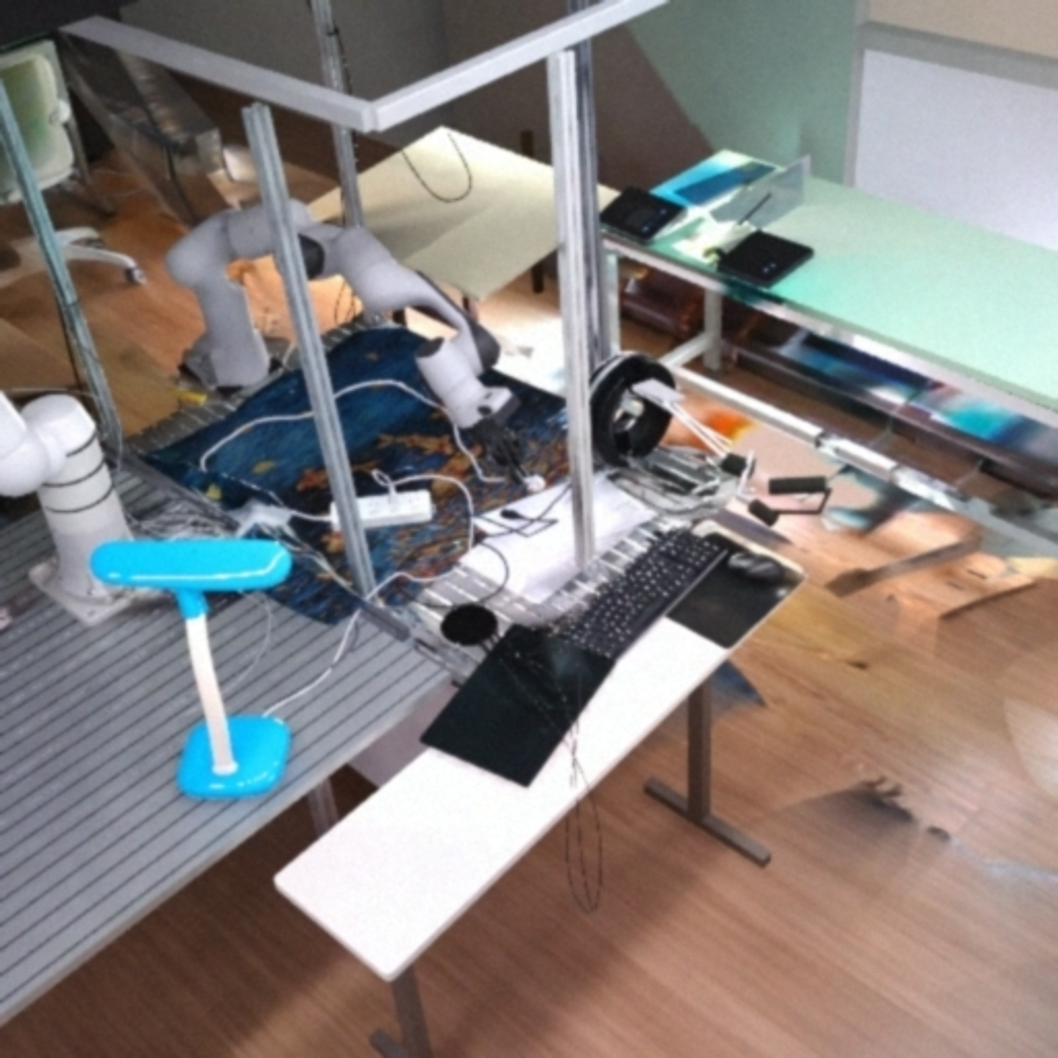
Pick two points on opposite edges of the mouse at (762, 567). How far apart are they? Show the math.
Actual span ≈ 11.1 cm
Edge pixels: (727, 563), (785, 571)
Apparent span = √((785 - 727)² + (571 - 563)²) = 59 px
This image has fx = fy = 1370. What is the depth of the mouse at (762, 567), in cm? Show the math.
Distance = focal length · actual span / apparent span = 1370 · 11.1 / 59 = 257.7 cm
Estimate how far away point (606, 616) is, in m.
2.579
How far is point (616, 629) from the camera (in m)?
2.549
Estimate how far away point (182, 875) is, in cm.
209.5
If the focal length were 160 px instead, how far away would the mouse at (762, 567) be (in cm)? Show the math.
Distance = focal length · actual span / apparent span = 160 · 11.1 / 59 = 30.1 cm
